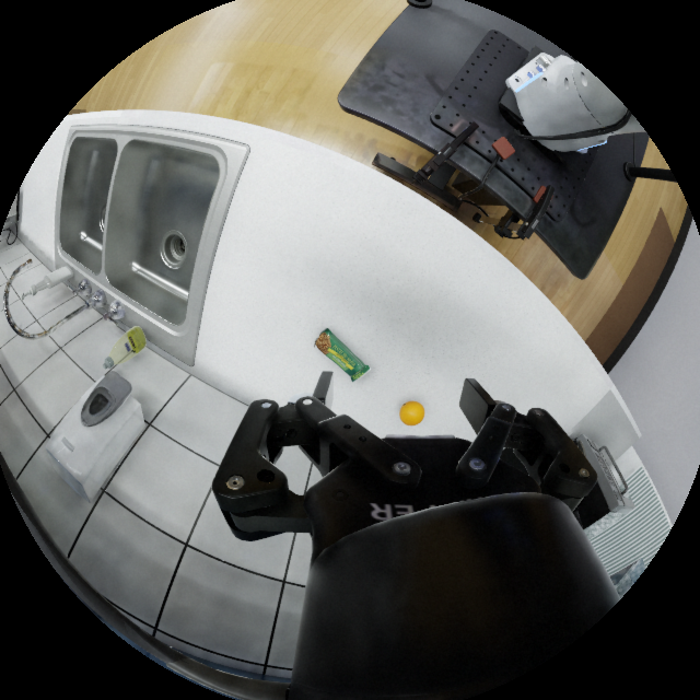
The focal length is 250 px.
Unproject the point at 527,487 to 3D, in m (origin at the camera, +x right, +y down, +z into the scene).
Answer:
(0.061, 0.047, 0.063)

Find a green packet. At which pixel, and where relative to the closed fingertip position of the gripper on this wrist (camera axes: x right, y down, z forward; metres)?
(329, 349), offset (-0.072, -0.022, 0.327)

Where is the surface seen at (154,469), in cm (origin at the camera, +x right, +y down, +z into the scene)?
(-40.9, 25.1, 37.9)

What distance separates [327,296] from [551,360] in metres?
0.55

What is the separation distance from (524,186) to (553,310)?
0.27 m

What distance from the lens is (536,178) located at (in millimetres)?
286

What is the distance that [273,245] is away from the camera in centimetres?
42.2

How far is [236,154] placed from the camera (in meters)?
0.33

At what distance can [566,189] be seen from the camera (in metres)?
0.28

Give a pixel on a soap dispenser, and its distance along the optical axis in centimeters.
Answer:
(114,386), 35.2 centimeters

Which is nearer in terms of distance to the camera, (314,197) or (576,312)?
(314,197)

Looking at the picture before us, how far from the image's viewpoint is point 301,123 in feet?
2.86

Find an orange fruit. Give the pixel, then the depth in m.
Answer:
(416, 411), 0.535 m

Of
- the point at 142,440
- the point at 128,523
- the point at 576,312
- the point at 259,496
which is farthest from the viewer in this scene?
the point at 576,312

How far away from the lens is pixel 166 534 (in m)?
0.30

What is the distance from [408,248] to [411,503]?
41.3cm

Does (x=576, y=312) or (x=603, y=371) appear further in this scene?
(x=576, y=312)

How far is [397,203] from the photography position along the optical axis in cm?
36.6

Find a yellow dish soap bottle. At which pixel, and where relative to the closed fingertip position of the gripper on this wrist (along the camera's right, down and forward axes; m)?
(126,346), offset (-0.624, -0.031, 0.317)

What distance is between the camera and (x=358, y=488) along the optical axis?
0.229ft

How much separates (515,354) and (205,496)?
2.415 ft
